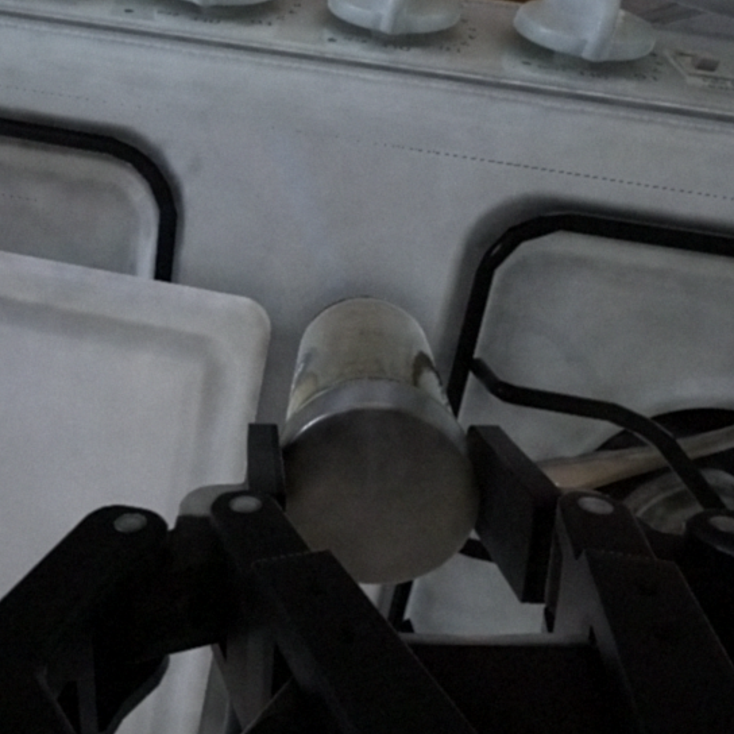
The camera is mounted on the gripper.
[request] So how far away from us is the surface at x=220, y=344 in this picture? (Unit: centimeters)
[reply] ~20.7 centimetres
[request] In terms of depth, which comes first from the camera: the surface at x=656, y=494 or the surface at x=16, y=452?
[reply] the surface at x=16, y=452
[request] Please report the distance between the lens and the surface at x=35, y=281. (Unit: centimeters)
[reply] ~19.6 centimetres
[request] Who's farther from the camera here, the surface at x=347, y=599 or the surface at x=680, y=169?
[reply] the surface at x=680, y=169
